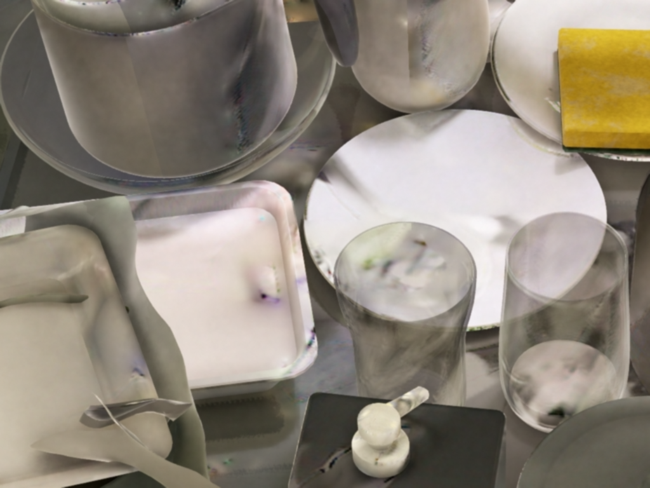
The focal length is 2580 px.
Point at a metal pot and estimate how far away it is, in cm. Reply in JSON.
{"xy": [183, 100], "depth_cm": 155.1}
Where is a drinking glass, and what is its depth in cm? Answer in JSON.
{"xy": [544, 337], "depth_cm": 139.0}
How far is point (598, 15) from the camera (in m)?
1.682
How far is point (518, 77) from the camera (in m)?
1.635
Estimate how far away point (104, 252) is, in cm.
138.6
